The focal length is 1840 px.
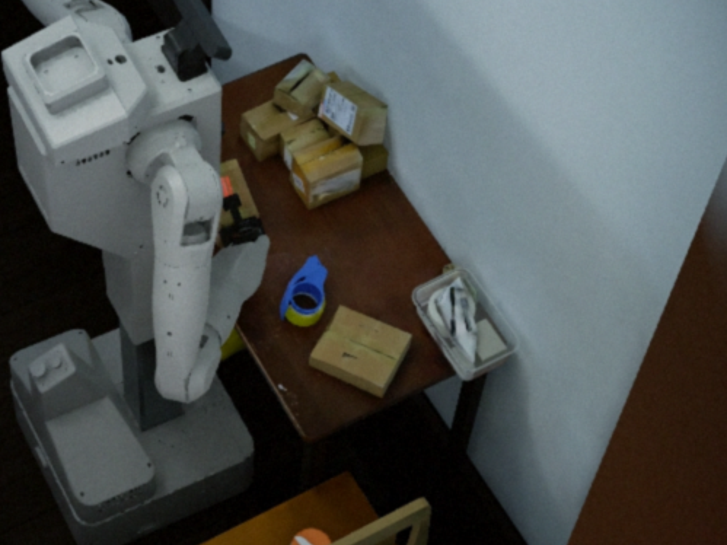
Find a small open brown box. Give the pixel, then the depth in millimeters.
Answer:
[309, 89], 4547 millimeters

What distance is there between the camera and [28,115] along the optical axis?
3576 millimetres

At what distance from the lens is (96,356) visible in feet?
15.492

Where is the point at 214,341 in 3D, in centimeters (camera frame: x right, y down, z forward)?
(-31.5, 14.7, 390.7)

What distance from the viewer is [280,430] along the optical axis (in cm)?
506.6

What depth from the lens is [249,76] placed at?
4.752m

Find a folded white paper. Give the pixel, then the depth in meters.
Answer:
[468, 344], 4.300 meters

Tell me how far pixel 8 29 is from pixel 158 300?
2293 millimetres

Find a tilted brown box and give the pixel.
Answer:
[359, 107]

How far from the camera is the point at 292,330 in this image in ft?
14.299

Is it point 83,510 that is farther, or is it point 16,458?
point 16,458

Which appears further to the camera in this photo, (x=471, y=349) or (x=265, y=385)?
(x=265, y=385)

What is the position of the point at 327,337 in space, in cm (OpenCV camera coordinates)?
(-8.5, 15.1, 429.9)

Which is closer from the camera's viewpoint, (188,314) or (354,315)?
(188,314)

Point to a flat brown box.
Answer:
[357, 341]

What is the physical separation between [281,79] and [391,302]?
71.6 cm

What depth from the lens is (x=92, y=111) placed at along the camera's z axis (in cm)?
350.3

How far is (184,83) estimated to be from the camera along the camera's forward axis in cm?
365.0

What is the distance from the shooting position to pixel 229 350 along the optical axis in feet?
16.693

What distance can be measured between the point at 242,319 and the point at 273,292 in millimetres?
107

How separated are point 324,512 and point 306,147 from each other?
0.888m
